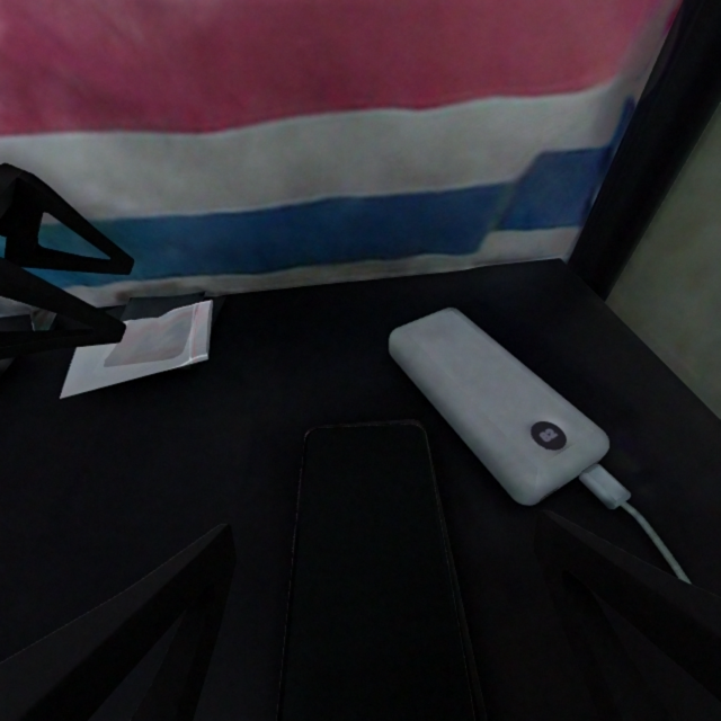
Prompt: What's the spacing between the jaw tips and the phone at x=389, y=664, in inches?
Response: around 3.2 in

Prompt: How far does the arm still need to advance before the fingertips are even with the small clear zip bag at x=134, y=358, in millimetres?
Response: around 184 mm

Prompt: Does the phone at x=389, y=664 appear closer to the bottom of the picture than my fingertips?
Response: yes

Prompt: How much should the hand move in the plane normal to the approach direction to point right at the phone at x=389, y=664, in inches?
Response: right 0.2 in, down 3.2 in

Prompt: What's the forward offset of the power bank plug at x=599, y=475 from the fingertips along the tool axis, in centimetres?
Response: around 8.6 cm

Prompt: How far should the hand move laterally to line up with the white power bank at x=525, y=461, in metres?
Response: right 0.083 m

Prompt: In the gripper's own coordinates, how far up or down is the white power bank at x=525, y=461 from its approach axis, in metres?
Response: down 0.031 m

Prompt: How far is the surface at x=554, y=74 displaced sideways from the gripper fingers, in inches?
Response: right 5.0 in

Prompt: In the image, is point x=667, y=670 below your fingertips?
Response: yes

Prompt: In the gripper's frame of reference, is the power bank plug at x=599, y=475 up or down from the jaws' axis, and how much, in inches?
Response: down 1.6 in

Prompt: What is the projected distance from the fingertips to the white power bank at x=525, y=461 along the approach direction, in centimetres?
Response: around 8.4 cm

